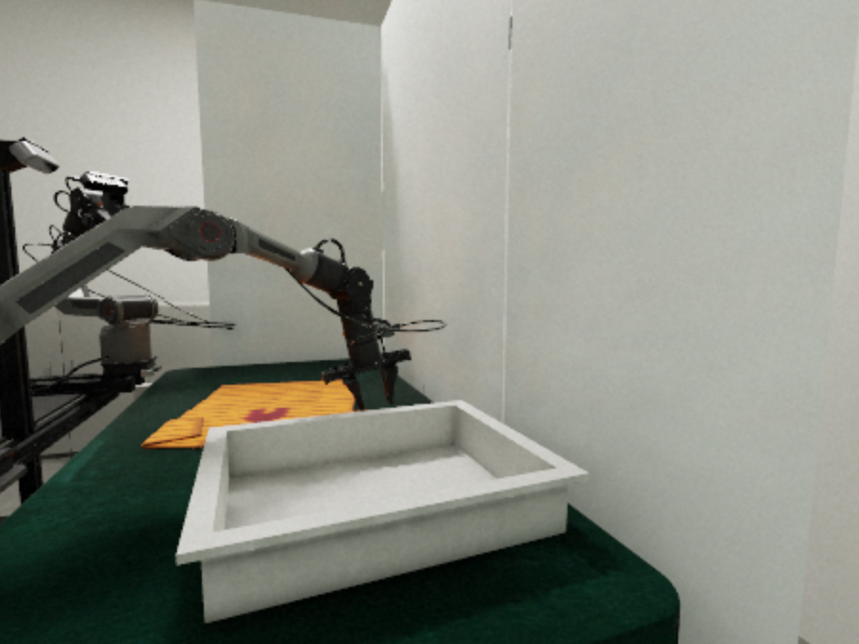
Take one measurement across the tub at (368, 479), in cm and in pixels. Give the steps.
True span ≈ 36.7 cm
Opposite edges: (183, 532), (536, 442)
Apparent span = sqrt((536 - 183)^2 + (532 - 442)^2) = 364 px
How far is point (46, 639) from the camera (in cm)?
33.2
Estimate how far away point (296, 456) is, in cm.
61.5
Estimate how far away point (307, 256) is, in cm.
70.9
